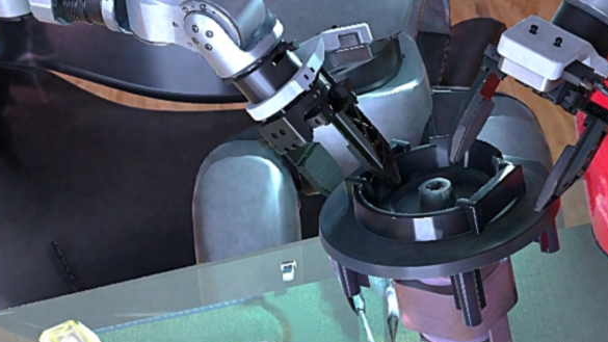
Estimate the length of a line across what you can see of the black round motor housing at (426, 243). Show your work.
True size ≈ 15.6 cm
Opposite edges: (325, 200), (515, 282)
Apparent size = √((515 - 325)² + (282 - 200)²) = 207 px
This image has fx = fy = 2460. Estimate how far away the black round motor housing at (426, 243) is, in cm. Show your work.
Depth = focal length × true size / apparent size = 2460 × 15.6 / 207 = 185.4 cm
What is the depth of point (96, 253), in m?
2.803
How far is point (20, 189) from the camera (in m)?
2.836
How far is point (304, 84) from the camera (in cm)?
182.2
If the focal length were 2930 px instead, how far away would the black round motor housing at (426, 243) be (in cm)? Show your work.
Depth = focal length × true size / apparent size = 2930 × 15.6 / 207 = 220.8 cm
